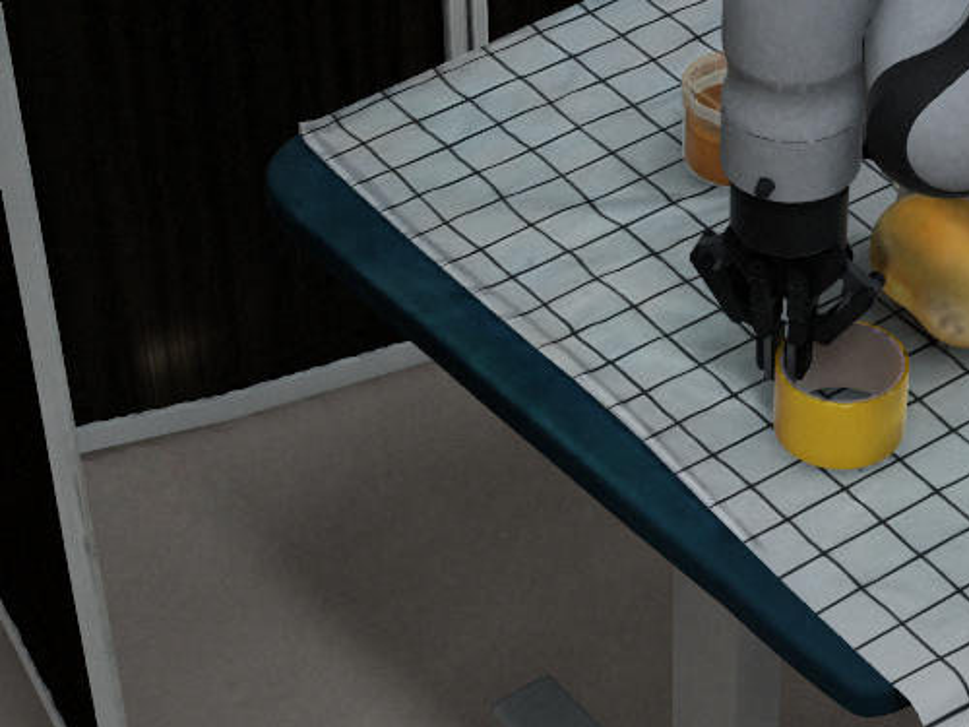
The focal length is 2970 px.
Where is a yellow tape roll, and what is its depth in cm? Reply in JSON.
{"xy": [871, 373], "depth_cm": 198.5}
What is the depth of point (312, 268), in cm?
294.4
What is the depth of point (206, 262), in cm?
287.8
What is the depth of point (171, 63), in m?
2.717
